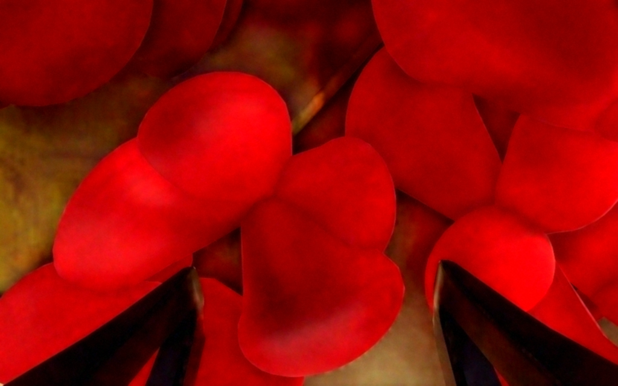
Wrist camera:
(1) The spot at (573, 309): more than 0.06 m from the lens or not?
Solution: Yes
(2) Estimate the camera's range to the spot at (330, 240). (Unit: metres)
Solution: 0.114
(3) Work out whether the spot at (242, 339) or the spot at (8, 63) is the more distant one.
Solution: spot at (242, 339)
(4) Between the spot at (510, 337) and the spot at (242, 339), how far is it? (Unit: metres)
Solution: 0.084
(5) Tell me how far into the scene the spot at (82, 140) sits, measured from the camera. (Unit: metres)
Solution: 0.140
